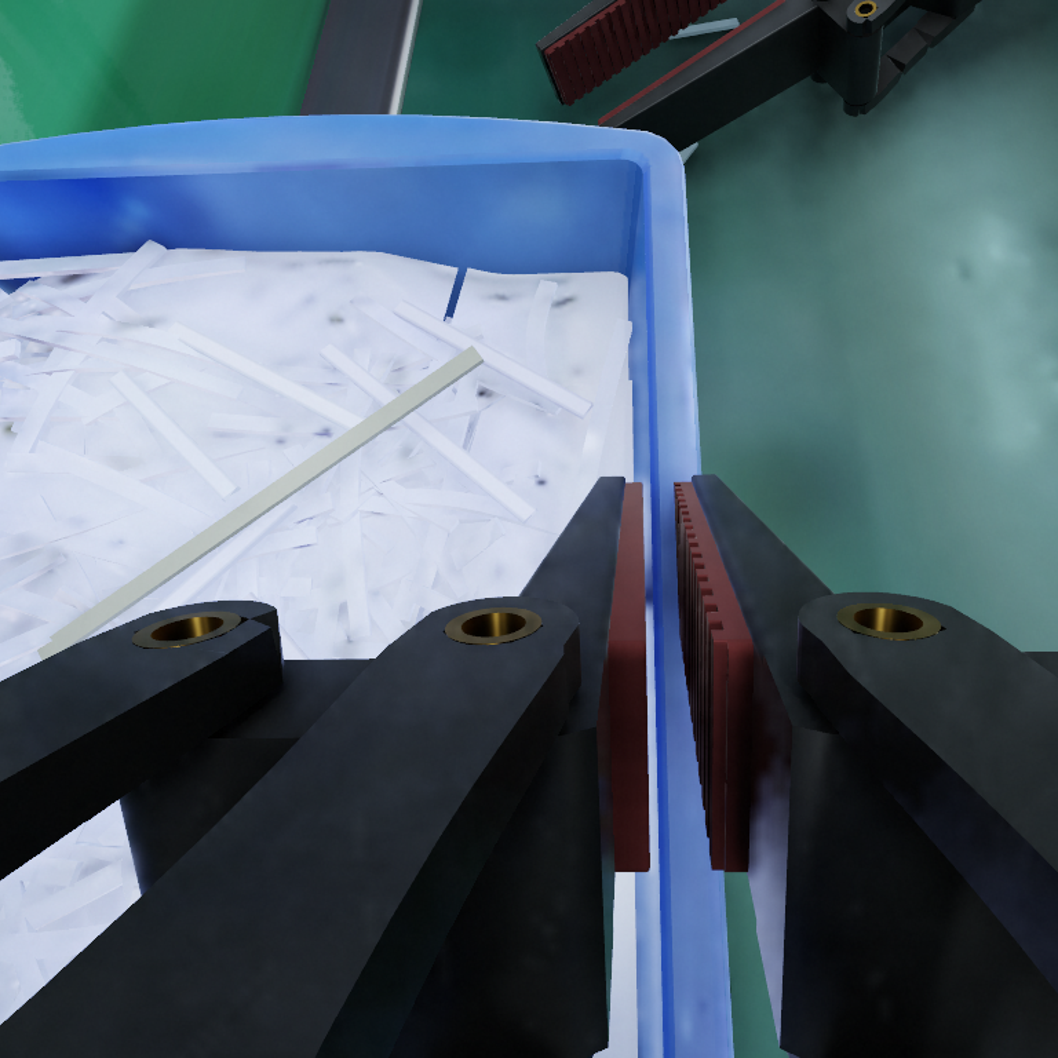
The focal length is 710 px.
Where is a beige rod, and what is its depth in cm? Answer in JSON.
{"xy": [267, 504], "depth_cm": 14.9}
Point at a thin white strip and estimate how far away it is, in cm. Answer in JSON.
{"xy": [225, 481], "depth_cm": 14.9}
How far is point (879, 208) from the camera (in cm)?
25.1
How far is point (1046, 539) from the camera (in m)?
0.199
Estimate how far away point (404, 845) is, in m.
0.025
